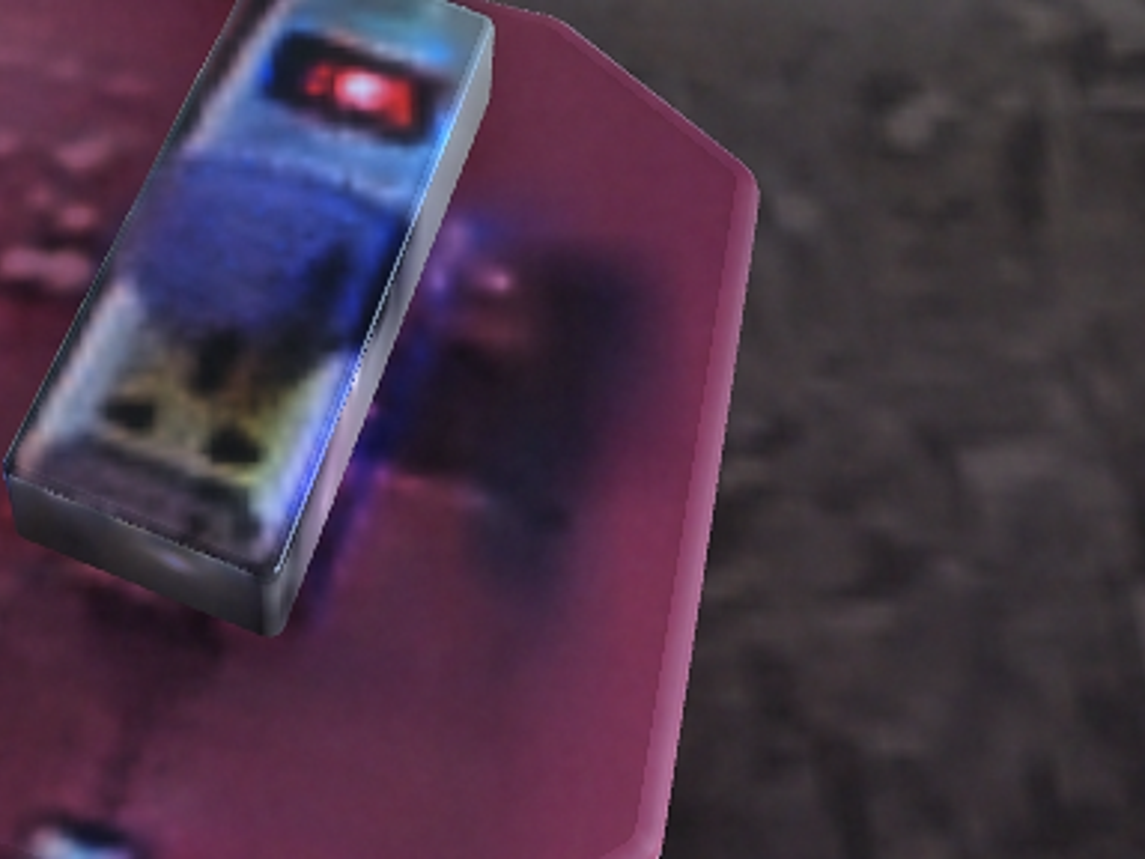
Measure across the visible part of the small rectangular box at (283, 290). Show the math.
True span ≈ 5.3 cm
Edges: (122, 228), (396, 334)
Span in the image = sqrt((396 - 122)^2 + (334 - 228)^2) = 294 px
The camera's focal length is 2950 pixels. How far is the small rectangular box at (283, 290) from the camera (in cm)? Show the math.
Depth = focal length * true span / span in the image = 2950 * 5.3 / 294 = 53.2 cm
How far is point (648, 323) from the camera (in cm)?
55.6
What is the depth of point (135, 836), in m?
0.499
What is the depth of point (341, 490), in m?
0.535
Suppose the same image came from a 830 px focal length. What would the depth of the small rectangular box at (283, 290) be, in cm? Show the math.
Depth = focal length * true span / span in the image = 830 * 5.3 / 294 = 15.0 cm
